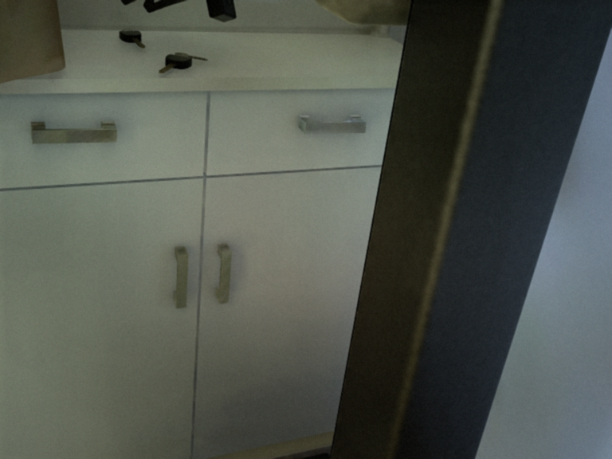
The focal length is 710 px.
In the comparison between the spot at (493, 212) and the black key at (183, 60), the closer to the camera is the spot at (493, 212).
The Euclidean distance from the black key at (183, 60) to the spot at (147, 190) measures 18.7 centimeters.
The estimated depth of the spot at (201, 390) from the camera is 122.1 centimeters.
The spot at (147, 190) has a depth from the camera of 99.7 centimeters.
